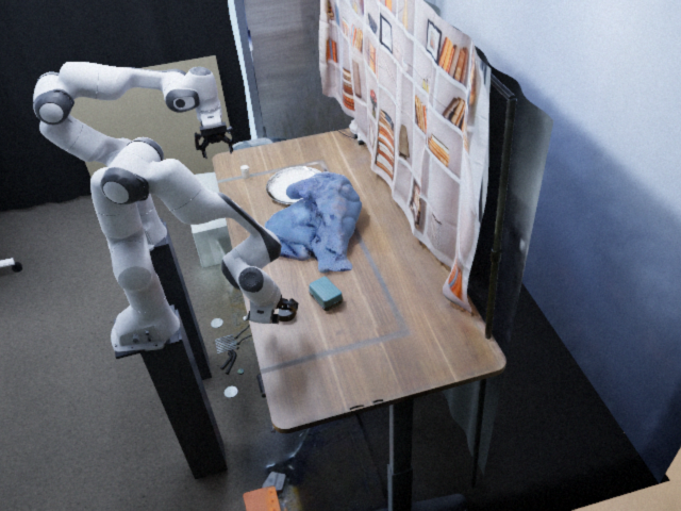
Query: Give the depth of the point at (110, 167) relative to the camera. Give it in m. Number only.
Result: 1.61
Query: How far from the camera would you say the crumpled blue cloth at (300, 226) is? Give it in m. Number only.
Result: 2.40
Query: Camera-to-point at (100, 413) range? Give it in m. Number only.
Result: 2.93
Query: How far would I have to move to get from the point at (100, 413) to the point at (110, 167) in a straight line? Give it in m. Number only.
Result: 1.71
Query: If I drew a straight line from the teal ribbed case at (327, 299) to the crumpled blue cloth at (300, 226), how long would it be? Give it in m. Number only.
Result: 0.39
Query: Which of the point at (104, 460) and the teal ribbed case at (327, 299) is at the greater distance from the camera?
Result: point at (104, 460)
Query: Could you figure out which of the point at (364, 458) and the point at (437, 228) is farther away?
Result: point at (364, 458)
